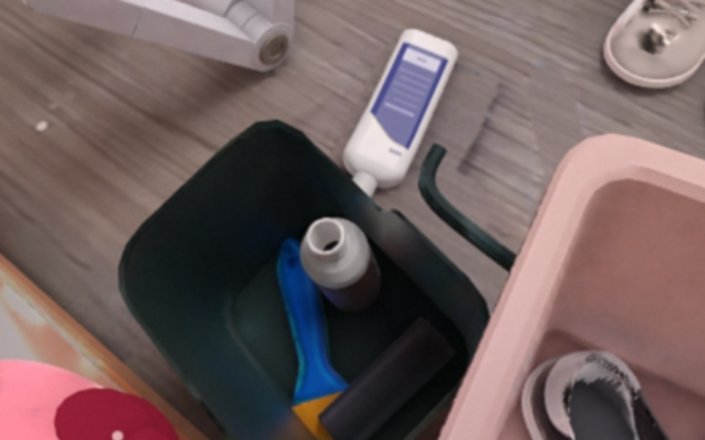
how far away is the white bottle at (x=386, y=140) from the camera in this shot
around 16.2 inches

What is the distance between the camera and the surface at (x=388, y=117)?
around 16.5 inches

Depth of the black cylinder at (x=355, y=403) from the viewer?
around 13.4 inches

